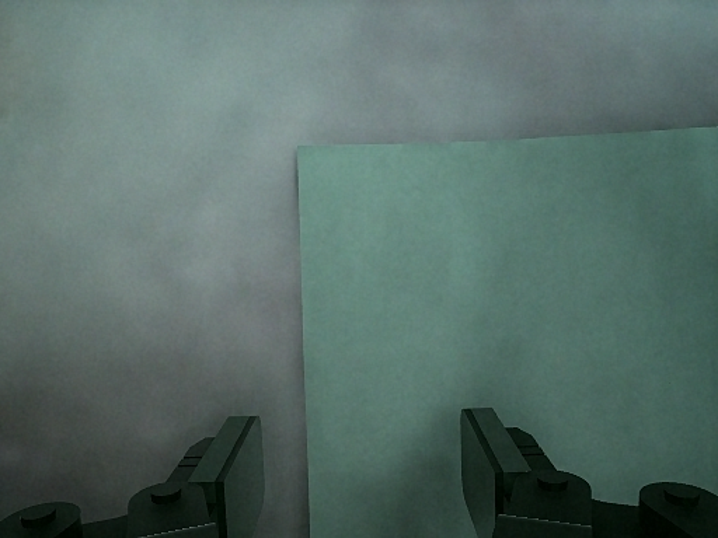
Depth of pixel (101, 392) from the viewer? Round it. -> 0.16 metres.
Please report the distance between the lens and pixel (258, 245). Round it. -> 0.17 metres.
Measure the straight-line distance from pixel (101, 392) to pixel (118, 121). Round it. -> 0.07 metres.
